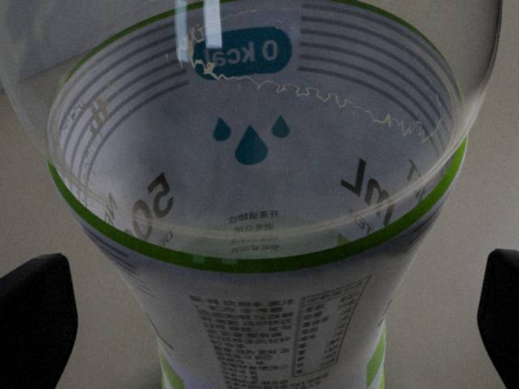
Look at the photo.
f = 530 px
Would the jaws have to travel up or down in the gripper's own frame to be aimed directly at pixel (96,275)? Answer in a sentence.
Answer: To aim directly at pixel (96,275), the end effector must shift, in its own frame, down.
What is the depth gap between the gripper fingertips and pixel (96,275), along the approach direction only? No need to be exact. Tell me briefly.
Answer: About 9 cm.
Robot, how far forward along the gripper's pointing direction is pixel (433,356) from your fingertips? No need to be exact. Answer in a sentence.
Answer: I'd say 5 cm.
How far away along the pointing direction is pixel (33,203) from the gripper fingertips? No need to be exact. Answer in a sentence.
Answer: I'd say 13 cm.
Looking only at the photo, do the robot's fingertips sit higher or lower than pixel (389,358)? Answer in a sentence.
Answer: In the photo, the robot's fingertips appear higher than pixel (389,358).
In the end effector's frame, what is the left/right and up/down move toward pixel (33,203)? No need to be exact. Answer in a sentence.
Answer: The sideways and vertical offset from the gripper's axis to pixel (33,203) is 12 cm left and 4 cm down.
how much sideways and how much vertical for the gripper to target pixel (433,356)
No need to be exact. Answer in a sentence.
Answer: 6 cm right and 7 cm down should do it.
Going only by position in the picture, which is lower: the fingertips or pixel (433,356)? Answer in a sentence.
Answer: Pixel (433,356) is lower in the picture.
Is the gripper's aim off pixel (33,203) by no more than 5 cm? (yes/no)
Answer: no
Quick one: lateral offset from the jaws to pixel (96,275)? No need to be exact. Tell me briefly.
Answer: Roughly 8 cm left.
